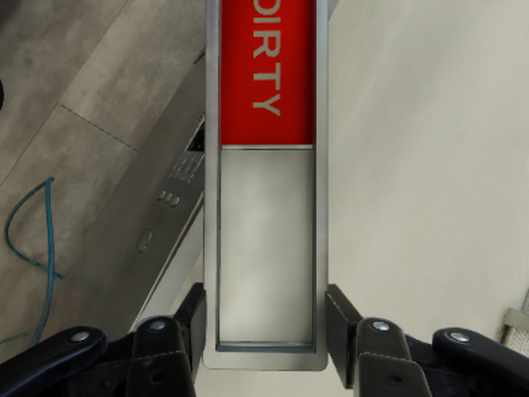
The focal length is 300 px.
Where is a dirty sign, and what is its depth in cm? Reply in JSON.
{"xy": [266, 23], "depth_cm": 12.7}
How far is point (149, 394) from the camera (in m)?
0.050
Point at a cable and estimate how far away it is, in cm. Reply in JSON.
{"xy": [38, 329], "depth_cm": 39.1}
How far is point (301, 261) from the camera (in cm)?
12.1
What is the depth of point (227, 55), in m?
0.127
